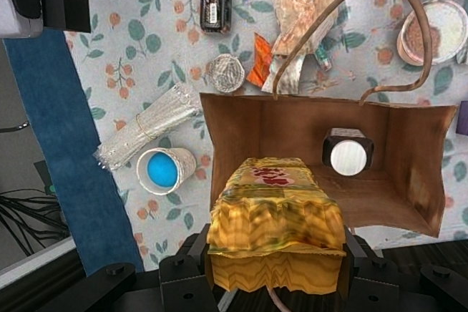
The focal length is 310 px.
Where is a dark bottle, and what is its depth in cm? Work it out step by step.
Position in the image: (215, 15)
Opposite edges: (200, 4), (231, 5)
Size in the image = √((231 − 200)² + (5 − 4)²) = 31 px
Real size ≈ 4.8 cm
Depth = focal length × real size / size in the image = 310 × 4.8 / 31 = 48.0 cm
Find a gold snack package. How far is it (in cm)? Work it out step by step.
Position in the image: (295, 231)
Opposite edges: (211, 223), (344, 227)
Size in the image = √((344 − 211)² + (227 − 223)²) = 133 px
Real size ≈ 5.5 cm
Depth = focal length × real size / size in the image = 310 × 5.5 / 133 = 12.8 cm
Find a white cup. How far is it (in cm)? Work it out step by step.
Position in the image: (184, 157)
Opposite edges: (136, 170), (193, 172)
Size in the image = √((193 − 136)² + (172 − 170)²) = 57 px
Real size ≈ 9.6 cm
Depth = focal length × real size / size in the image = 310 × 9.6 / 57 = 52.2 cm
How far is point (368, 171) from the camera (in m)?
0.490
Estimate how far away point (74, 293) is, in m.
0.087
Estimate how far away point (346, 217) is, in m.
0.287
